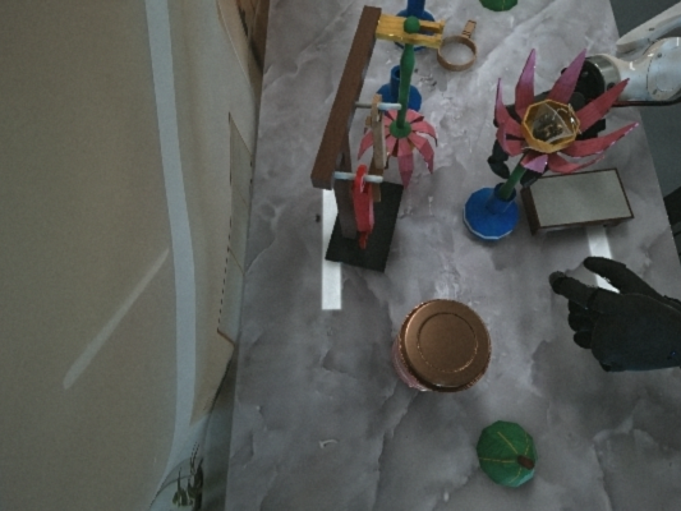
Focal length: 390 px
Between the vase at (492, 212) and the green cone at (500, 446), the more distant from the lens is the vase.
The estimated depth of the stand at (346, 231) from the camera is 630 millimeters.
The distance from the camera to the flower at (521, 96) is 443 millimeters.
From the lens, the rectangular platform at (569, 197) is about 615 millimeters away.
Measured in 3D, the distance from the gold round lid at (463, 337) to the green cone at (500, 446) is 211 millimeters.
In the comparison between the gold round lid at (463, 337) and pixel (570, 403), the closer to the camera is the gold round lid at (463, 337).
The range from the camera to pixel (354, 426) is 574 millimeters.
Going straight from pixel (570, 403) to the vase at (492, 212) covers 300 millimeters.
